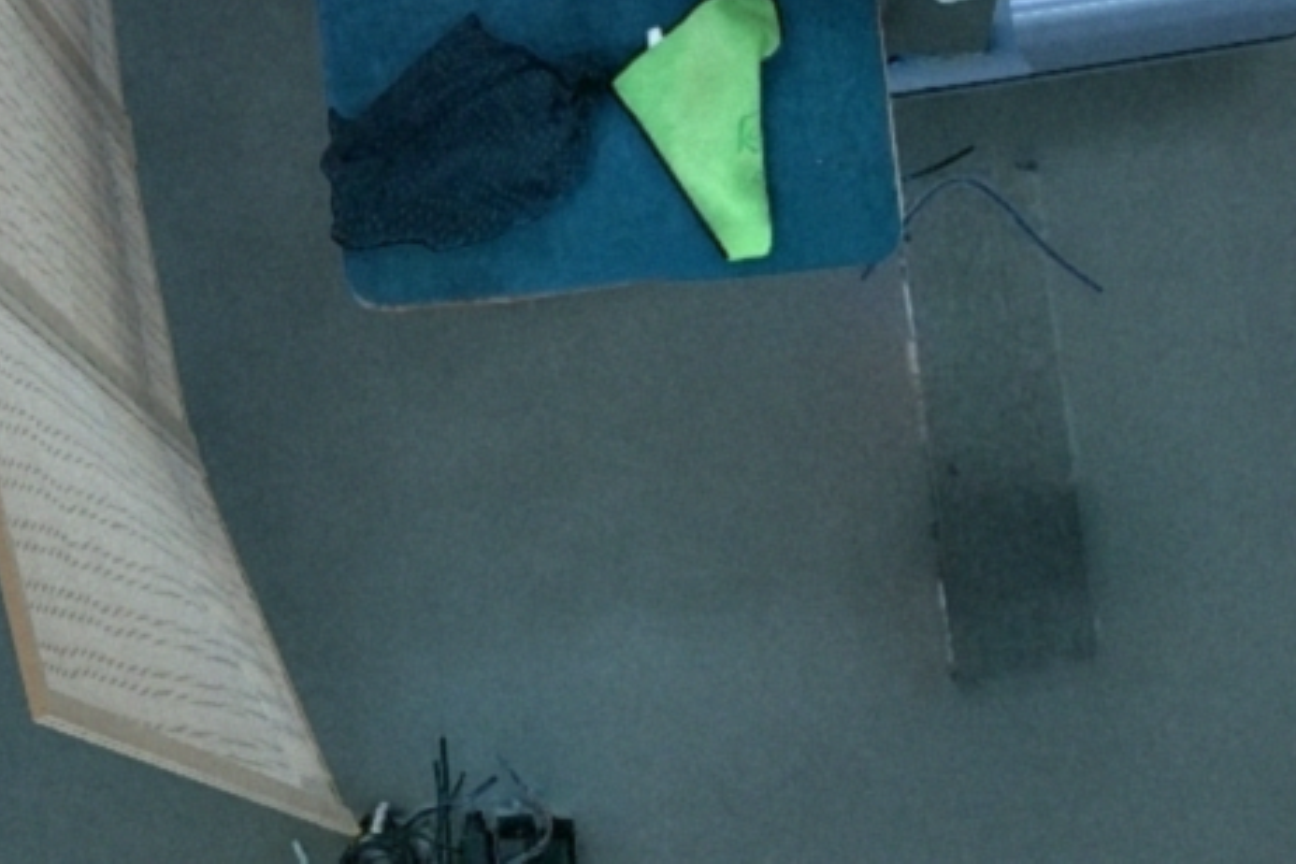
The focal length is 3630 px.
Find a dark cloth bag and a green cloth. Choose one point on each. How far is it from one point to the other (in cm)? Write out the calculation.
Dark cloth bag: pixel (492, 116), depth ≈ 452.1 cm
Green cloth: pixel (705, 108), depth ≈ 451.8 cm
Gap in the image plane ≈ 26.6 cm
Depth gap = 452.1 − 451.8 = 0.3 cm
Total distance = √(gap in the image plane² + depth gap²) = √(26.6² + 0.3²) = 26.6 cm
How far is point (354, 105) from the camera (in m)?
4.561
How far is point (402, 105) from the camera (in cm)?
453.6
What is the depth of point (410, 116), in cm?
452.7
